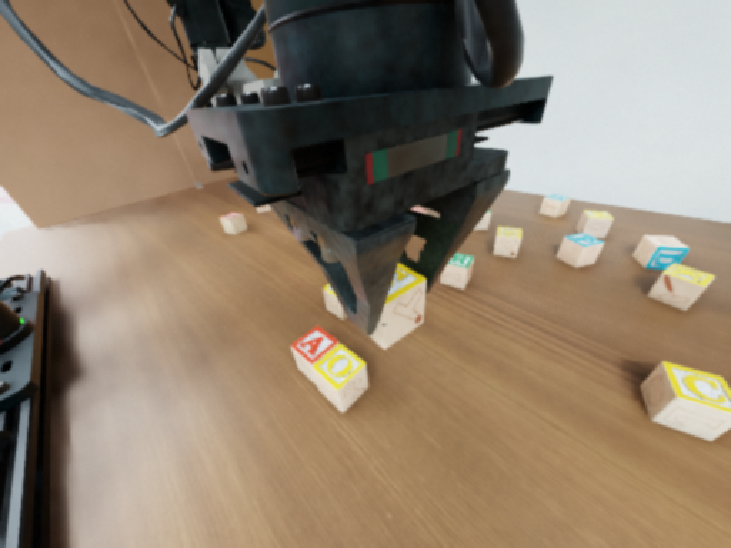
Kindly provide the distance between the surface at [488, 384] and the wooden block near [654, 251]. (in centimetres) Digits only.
27.8

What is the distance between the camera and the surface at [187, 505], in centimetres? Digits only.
15.7

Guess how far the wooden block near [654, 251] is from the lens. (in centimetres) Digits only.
30.1

